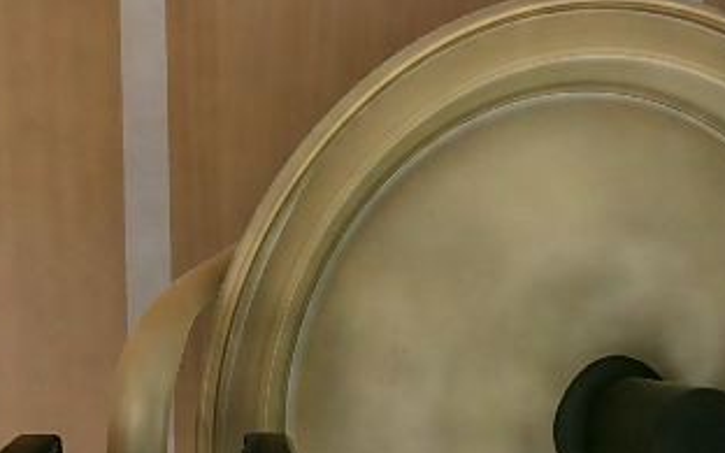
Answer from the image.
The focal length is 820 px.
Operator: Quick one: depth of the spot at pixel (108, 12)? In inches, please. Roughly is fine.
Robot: 8in
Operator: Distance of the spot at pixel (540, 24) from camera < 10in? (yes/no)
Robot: yes
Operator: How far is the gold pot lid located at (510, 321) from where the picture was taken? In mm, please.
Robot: 159mm
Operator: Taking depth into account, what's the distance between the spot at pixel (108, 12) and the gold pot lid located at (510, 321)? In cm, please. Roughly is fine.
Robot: 12cm
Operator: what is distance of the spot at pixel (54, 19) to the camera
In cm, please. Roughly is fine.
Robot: 20cm
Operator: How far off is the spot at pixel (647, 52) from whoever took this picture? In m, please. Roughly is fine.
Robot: 0.17m
